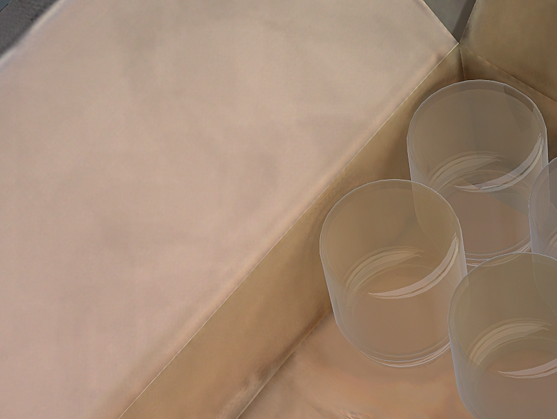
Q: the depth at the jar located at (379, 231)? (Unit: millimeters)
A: 950 millimeters
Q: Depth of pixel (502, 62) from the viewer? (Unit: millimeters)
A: 977 millimeters
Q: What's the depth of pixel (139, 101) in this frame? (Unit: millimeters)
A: 927 millimeters
